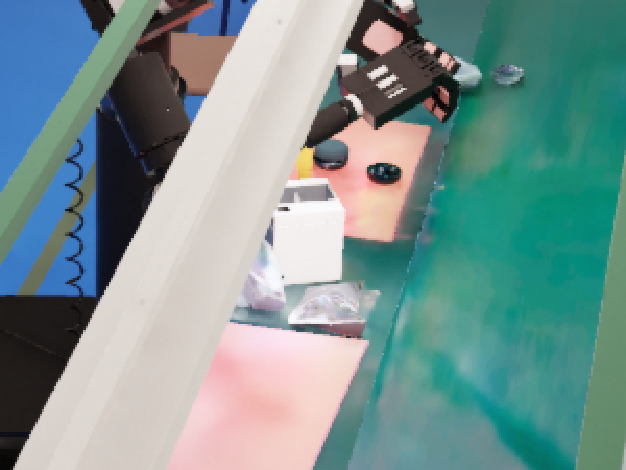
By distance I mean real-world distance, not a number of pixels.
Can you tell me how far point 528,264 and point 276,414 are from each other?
72.1cm

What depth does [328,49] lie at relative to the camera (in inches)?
116.06

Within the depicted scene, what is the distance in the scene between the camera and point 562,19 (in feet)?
18.382

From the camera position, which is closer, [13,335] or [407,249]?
[407,249]

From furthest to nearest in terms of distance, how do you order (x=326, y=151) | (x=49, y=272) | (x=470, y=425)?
(x=49, y=272) > (x=326, y=151) > (x=470, y=425)

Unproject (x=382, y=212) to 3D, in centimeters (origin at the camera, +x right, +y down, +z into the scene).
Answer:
(13.3, -4.4, 473.6)

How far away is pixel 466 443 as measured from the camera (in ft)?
13.253

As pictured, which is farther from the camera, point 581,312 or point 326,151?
point 326,151

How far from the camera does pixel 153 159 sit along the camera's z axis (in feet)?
13.413

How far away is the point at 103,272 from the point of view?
4849 millimetres

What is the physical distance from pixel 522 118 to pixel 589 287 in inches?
27.93

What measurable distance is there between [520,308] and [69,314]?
44.55 inches

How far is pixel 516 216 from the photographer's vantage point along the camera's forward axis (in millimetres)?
4752

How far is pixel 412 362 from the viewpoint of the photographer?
425.9 cm

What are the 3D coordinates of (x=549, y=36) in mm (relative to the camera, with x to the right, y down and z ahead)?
(524, -438, 5517)

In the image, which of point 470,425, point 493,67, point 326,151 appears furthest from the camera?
point 493,67

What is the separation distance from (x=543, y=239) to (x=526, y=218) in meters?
0.086

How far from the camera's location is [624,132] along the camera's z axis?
509.8 cm

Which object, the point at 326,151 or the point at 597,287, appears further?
the point at 326,151

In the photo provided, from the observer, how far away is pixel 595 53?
5447mm

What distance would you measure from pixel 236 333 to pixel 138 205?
0.530 meters

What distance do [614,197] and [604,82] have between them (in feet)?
1.763

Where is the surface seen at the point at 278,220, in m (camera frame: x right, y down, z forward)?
(-0.061, -0.026, 4.403)
